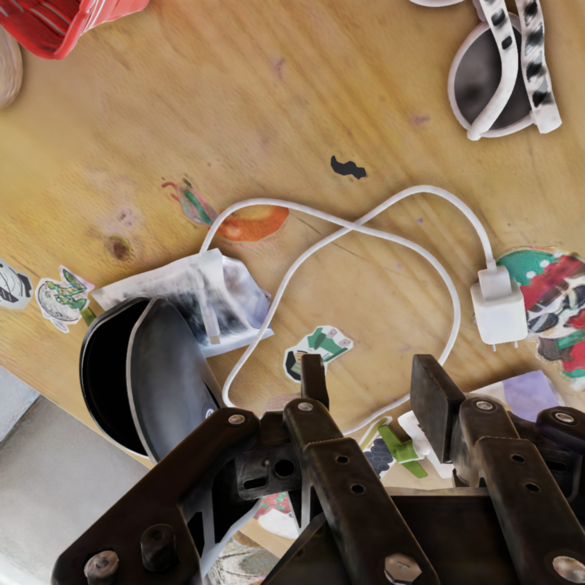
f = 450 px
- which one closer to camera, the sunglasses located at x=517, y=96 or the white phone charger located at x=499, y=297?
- The sunglasses.
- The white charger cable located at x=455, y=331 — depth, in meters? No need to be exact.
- 0.28 m.
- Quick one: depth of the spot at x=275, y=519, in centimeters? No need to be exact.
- 47 cm.
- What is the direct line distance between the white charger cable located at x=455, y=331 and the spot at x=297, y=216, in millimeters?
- 119 mm.
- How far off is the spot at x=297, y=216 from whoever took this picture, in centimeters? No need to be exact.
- 27 cm.
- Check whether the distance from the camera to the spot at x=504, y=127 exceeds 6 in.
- Yep.
